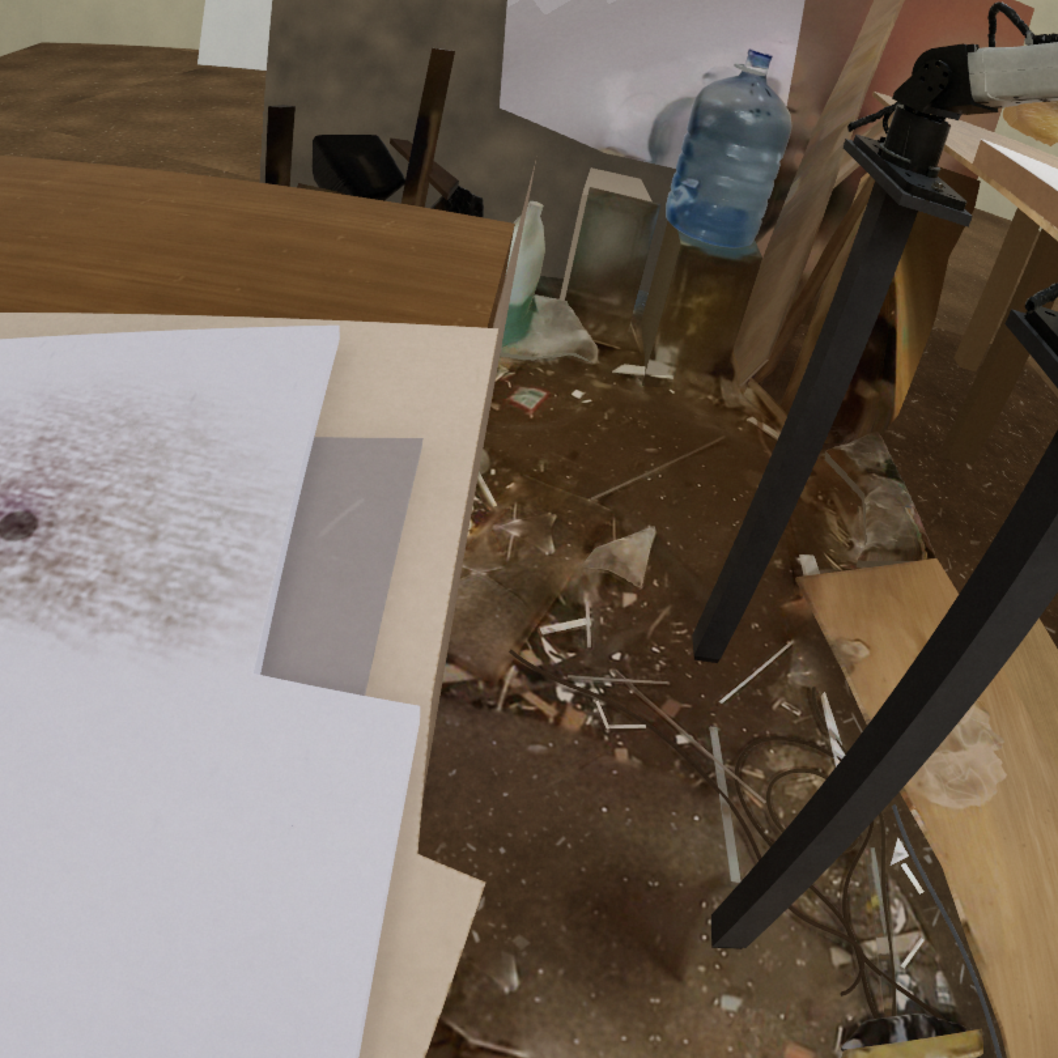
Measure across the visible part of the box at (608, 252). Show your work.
True size ~ 18.5 cm
Endpoints: (571, 243), (645, 262)
Apparent size = sqrt((645 - 571)**2 + (262 - 243)**2) = 76 px
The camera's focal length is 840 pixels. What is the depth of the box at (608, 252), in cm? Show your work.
Distance from the camera = focal length * true size / apparent size = 840 * 18.5 / 76 = 204.5 cm
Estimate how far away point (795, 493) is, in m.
1.025
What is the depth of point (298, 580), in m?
0.168
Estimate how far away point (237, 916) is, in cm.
10.3
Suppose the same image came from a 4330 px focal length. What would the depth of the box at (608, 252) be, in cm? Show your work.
Distance from the camera = focal length * true size / apparent size = 4330 * 18.5 / 76 = 1054.0 cm
